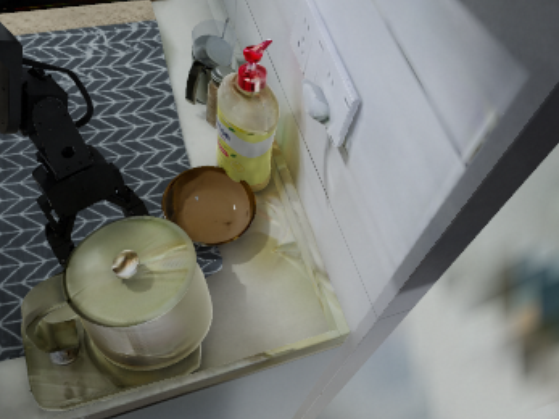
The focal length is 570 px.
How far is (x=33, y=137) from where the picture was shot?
0.68m

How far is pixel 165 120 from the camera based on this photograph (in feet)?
3.19

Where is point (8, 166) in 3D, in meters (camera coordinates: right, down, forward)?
(-0.418, -0.066, 0.900)

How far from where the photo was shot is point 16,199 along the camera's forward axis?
0.87m

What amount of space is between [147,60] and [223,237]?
38.3 centimetres

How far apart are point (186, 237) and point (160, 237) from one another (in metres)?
0.03

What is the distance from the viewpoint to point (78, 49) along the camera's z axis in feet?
3.38

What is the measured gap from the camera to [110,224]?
0.65 metres

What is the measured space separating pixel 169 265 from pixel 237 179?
11.82 inches

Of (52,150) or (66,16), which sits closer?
(52,150)

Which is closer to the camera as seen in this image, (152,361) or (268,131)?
(152,361)

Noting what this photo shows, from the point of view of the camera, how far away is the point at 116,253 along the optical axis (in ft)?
2.05

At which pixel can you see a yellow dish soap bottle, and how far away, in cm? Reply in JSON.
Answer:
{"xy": [258, 116], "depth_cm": 77.0}

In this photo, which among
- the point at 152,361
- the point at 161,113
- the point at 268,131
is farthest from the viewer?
the point at 161,113

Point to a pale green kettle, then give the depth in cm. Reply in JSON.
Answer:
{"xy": [121, 298], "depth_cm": 60.3}

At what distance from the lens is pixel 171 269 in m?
0.62

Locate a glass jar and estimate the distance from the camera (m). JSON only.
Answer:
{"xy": [200, 73], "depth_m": 0.921}

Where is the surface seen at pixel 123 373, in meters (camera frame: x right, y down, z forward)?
(-0.200, 0.208, 0.736)

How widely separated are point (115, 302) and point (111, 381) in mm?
181

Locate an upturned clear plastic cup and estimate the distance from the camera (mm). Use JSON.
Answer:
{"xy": [213, 36], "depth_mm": 910}

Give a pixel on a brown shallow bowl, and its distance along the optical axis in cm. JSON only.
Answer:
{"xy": [218, 194], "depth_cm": 91.1}

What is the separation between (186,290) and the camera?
615 millimetres
